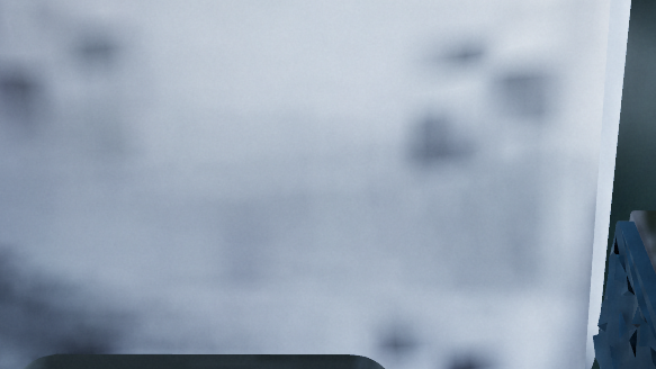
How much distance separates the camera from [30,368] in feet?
0.231

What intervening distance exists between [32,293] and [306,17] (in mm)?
52

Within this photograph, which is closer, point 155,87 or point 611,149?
point 155,87

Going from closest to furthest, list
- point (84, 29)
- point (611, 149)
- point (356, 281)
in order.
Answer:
point (84, 29) < point (356, 281) < point (611, 149)

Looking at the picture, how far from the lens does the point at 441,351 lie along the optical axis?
17.4 centimetres

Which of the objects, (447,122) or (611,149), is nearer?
(447,122)

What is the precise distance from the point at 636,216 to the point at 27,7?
80 mm

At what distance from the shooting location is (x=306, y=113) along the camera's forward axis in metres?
0.156

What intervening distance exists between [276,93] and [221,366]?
0.087 metres

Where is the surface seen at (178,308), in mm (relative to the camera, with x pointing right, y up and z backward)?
(-21, -17, -163)

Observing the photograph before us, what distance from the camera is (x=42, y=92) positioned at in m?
0.148

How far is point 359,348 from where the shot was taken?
0.171 meters

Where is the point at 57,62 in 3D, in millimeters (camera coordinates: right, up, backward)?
(-34, 15, -147)

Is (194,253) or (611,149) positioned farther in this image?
(611,149)

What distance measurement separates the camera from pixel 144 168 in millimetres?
154

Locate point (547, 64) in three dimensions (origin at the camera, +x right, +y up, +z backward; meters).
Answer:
(0.030, 0.016, -0.160)

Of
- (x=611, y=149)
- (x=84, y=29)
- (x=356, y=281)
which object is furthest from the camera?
(x=611, y=149)

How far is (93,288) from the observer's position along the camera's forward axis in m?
0.160

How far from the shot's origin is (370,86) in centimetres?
15.6

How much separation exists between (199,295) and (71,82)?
0.115ft

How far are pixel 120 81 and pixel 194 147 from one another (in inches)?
0.52

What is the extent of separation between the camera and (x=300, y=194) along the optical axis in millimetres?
160
